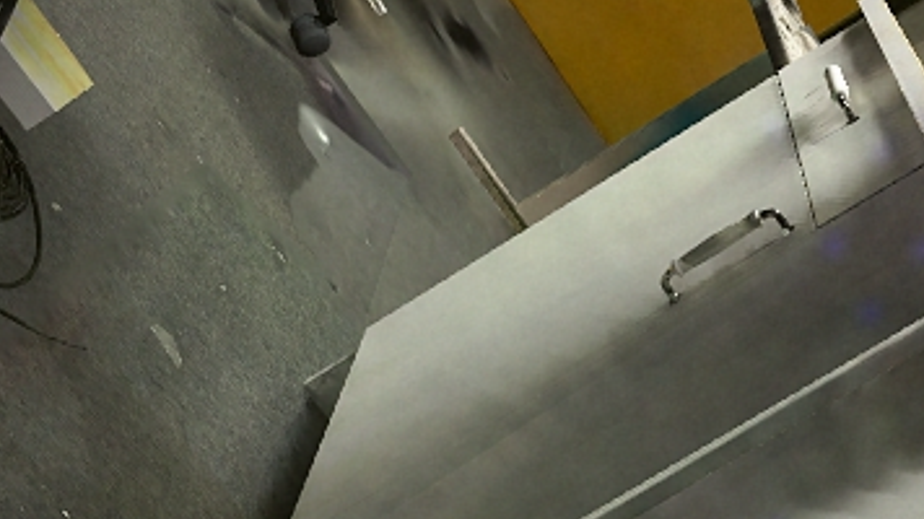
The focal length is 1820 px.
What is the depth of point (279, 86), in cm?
291.5
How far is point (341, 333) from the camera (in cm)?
259.3
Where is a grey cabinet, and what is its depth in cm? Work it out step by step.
Location: (746, 156)
Endpoints: (324, 435), (796, 152)
Size in pixels = √((796 - 324)² + (435 - 152)²) = 550 px
Actual size ≈ 62.0 cm
Depth = focal length · actual size / size in pixels = 1820 · 62.0 / 550 = 205.2 cm
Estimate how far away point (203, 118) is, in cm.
255.4
